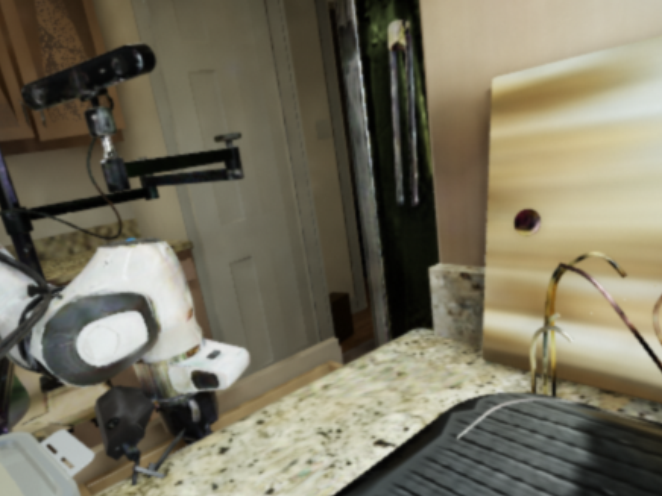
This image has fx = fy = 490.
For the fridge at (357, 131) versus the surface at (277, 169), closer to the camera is the fridge at (357, 131).
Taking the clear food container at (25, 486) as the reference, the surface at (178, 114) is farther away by 1697 mm.
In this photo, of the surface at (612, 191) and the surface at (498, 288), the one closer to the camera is the surface at (612, 191).
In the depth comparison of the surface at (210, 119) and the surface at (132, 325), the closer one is the surface at (132, 325).
